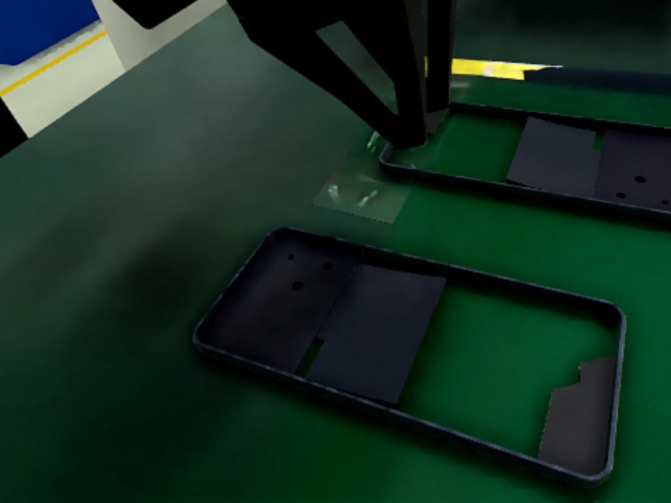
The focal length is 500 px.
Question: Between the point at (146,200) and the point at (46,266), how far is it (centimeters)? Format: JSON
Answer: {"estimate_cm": 6.2}

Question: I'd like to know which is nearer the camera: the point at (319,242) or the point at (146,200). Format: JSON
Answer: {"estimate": "point at (319,242)"}

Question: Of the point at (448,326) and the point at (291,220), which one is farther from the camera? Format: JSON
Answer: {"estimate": "point at (291,220)"}

